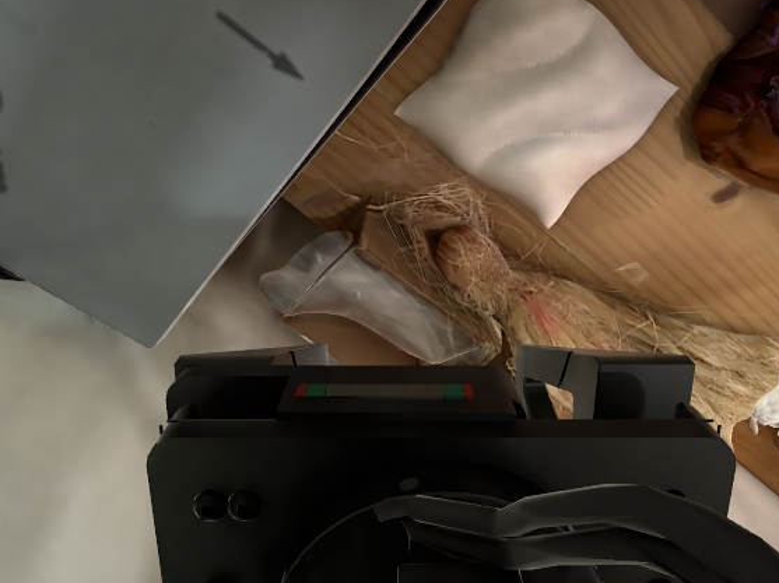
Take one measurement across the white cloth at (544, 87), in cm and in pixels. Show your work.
Real span: about 13.5 cm
Endpoints: (474, 180), (601, 13)
Span in pixels = sqrt((601 - 474)^2 + (180 - 13)^2) = 210 px
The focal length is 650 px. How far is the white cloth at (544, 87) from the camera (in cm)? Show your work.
Depth = focal length * real span / span in pixels = 650 * 13.5 / 210 = 41.8 cm
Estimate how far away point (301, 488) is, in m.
0.114
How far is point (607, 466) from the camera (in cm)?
11.2
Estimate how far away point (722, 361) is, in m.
0.508
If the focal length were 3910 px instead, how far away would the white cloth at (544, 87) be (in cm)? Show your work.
Depth = focal length * real span / span in pixels = 3910 * 13.5 / 210 = 251.4 cm
